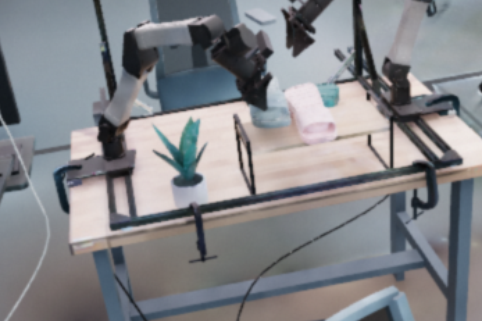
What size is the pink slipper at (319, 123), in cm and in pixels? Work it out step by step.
Real span: about 9.8 cm
Opposite edges: (298, 131), (333, 119)
Apparent span = sqrt((333 - 298)^2 + (131 - 119)^2) = 37 px
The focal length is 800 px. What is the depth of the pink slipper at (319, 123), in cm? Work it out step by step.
Depth = focal length * real span / apparent span = 800 * 9.8 / 37 = 211.9 cm
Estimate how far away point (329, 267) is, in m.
2.853
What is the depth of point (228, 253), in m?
3.547
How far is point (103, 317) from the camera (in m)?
3.256
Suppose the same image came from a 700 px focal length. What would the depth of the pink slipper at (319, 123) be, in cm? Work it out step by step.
Depth = focal length * real span / apparent span = 700 * 9.8 / 37 = 185.4 cm
